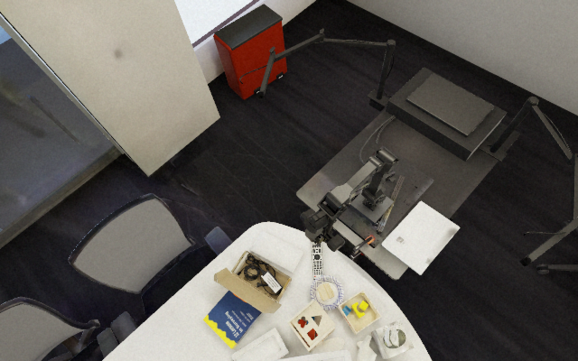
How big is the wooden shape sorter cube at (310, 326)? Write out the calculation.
True span ≈ 14.9 cm
Edge pixels: (298, 337), (326, 313)
Apparent span = √((326 - 298)² + (337 - 313)²) = 37 px
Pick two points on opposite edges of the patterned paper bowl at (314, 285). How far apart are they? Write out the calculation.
True span ≈ 14.8 cm
Edge pixels: (314, 281), (341, 302)
Apparent span = √((341 - 314)² + (302 - 281)²) = 34 px
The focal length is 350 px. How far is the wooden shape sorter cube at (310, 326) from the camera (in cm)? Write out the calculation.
Depth = focal length · true span / apparent span = 350 · 14.9 / 37 = 140.9 cm
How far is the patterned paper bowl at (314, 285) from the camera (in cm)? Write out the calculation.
Depth = focal length · true span / apparent span = 350 · 14.8 / 34 = 152.4 cm
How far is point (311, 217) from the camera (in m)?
1.166
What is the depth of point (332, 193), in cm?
116.3
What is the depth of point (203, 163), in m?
2.874
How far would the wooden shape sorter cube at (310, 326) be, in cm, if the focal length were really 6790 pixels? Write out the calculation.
Depth = focal length · true span / apparent span = 6790 · 14.9 / 37 = 2734.4 cm
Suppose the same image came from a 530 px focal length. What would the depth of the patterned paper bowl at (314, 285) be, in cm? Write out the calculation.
Depth = focal length · true span / apparent span = 530 · 14.8 / 34 = 230.7 cm
